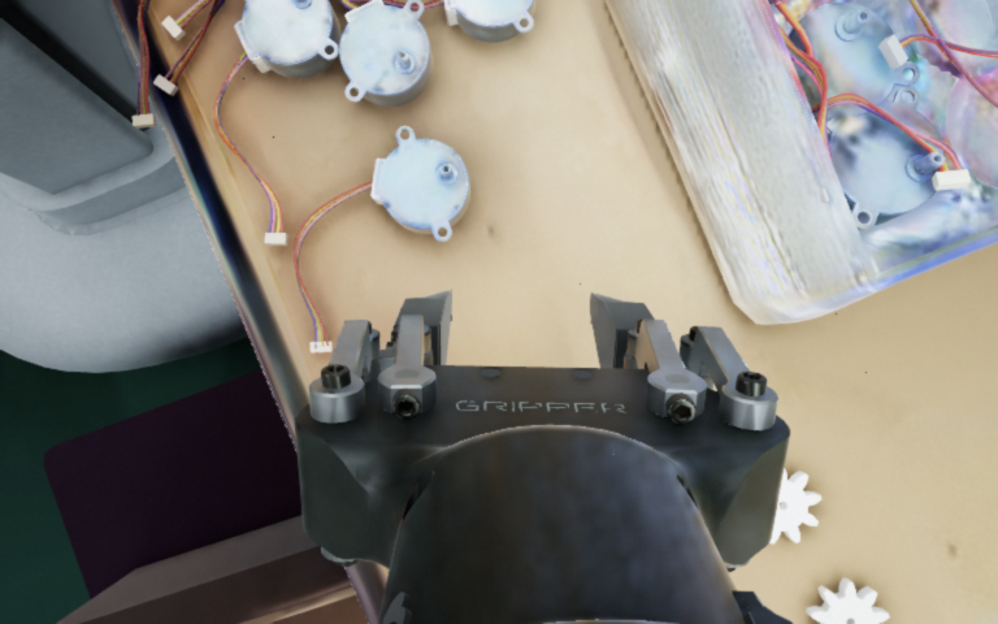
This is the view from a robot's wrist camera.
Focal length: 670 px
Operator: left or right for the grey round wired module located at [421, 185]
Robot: left
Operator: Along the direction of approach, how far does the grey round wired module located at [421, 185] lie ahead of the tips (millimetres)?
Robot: roughly 47 mm
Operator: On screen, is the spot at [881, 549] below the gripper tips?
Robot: yes
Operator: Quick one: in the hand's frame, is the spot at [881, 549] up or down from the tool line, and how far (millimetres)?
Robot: down 119 mm
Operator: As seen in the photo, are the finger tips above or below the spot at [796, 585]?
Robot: above
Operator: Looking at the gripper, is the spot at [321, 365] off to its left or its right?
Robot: left
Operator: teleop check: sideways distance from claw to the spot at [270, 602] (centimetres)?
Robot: left 14.1 cm
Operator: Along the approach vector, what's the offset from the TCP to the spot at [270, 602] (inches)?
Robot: roughly 3.5 in
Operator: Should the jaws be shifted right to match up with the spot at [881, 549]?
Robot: yes
